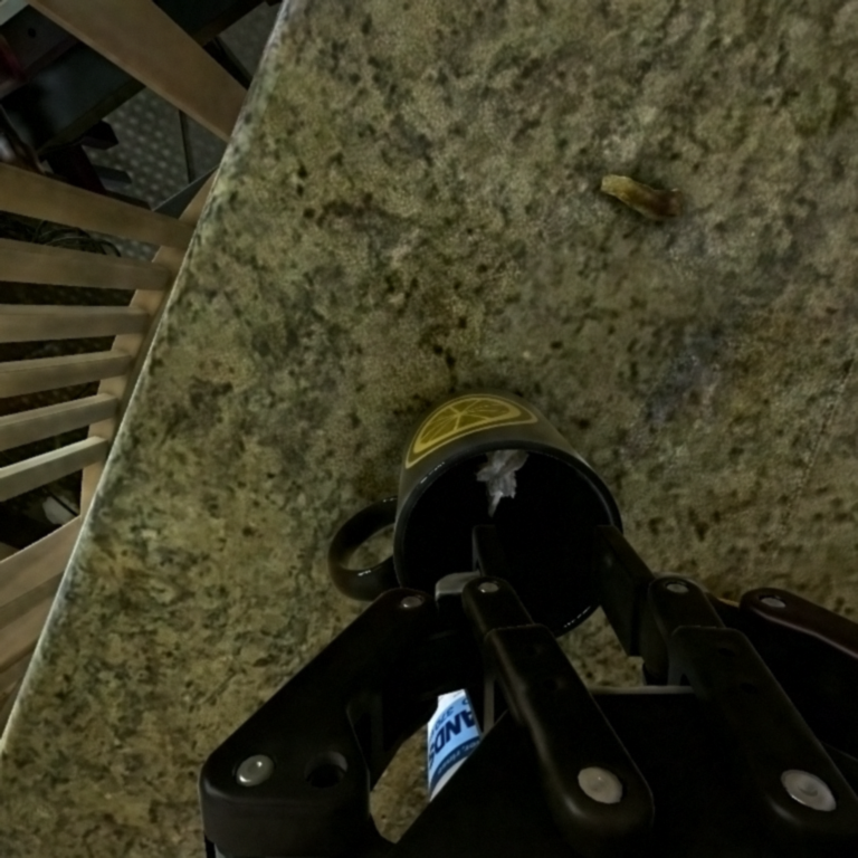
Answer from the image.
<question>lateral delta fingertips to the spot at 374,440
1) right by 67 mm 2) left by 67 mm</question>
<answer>2</answer>
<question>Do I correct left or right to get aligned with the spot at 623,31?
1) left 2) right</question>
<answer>2</answer>
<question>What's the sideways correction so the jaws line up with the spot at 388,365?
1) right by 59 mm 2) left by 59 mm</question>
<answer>2</answer>
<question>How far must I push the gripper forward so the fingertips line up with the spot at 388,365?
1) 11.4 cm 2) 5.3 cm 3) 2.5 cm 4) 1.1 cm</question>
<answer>1</answer>
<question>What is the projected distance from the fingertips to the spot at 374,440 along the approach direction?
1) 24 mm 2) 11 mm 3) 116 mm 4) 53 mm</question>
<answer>3</answer>
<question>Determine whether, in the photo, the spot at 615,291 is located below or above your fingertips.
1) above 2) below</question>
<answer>1</answer>
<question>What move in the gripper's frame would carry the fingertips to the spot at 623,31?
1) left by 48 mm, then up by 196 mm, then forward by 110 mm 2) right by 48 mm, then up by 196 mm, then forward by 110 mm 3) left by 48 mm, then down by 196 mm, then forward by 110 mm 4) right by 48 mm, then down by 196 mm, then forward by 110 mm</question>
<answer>2</answer>
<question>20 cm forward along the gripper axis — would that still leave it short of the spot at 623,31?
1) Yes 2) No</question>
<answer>2</answer>
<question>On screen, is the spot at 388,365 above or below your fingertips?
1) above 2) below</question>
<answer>1</answer>
